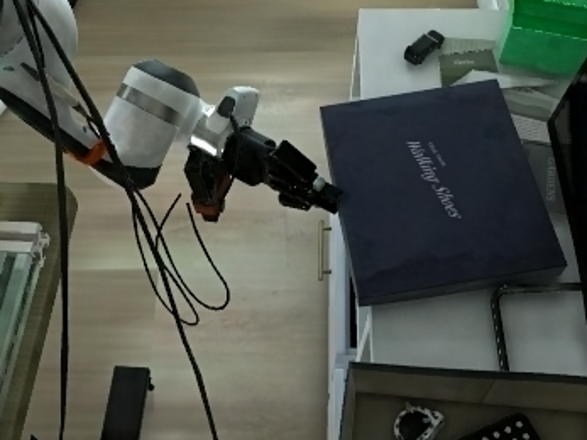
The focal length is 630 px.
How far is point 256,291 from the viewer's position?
57.41 inches

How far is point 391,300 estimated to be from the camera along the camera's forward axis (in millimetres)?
801

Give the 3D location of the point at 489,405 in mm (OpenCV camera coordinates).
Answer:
(228, 216, 726)

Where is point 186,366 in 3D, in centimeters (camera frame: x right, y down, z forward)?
(-23.6, 32.4, 137.0)

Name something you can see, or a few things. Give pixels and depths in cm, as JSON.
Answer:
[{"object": "blue box lid", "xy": [479, 200], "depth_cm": 84.3}, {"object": "white sunglasses", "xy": [420, 425], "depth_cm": 70.4}]

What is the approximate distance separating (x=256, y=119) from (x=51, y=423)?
0.91m

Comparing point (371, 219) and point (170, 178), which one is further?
point (170, 178)

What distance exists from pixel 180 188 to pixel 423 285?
94.5 cm

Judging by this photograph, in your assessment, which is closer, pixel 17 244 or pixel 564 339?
pixel 17 244

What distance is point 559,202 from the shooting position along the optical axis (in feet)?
2.86

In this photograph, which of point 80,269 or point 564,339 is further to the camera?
point 80,269

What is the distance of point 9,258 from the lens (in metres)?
0.69

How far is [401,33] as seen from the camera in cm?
104.7

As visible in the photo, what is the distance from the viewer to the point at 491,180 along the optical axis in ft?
2.81

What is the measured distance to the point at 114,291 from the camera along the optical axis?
1.46 m

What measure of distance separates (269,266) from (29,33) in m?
1.05

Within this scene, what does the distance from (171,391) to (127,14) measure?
3.844 ft

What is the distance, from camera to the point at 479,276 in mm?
789
